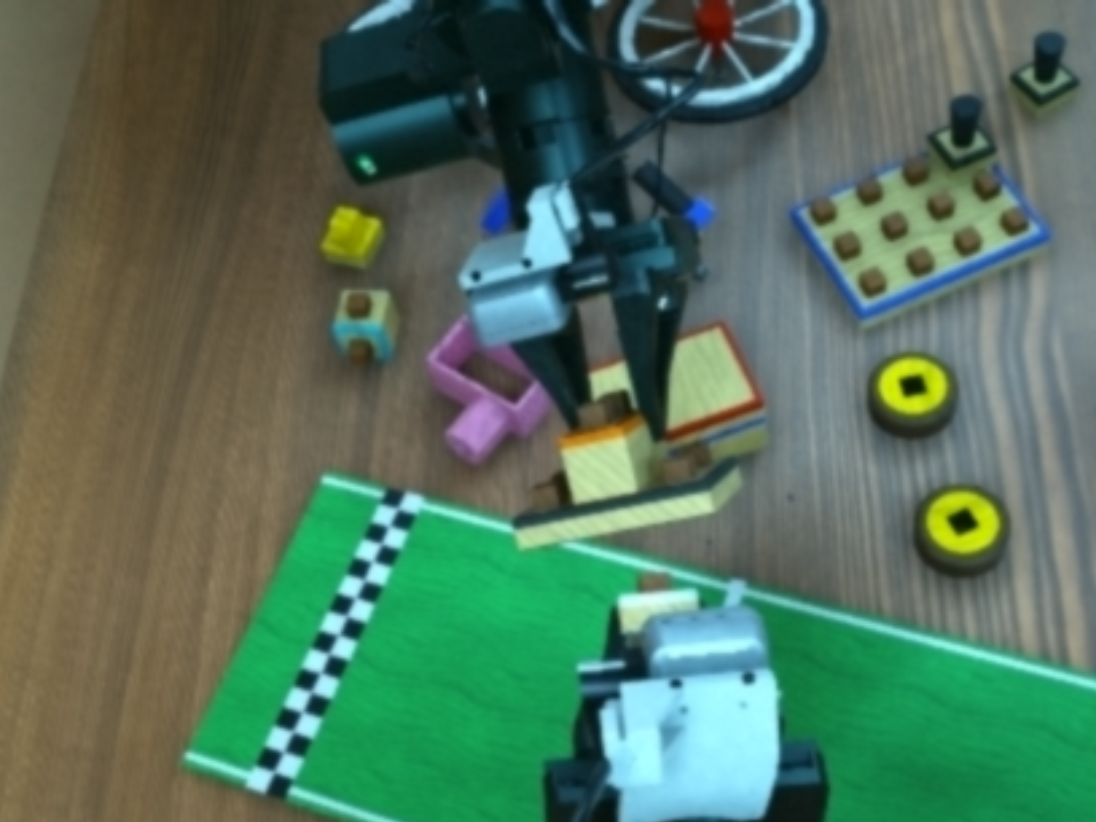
**Hey, how wide's the studded rectangular board? (Unit: cm) Digits only.**
13.1

**Depth estimate for the wooden block, please. (Unit: cm) Digits only.**
72.9

**What gripper opening do I need for the caster near (944, 552)? (Unit: cm) Digits only.**
5.1

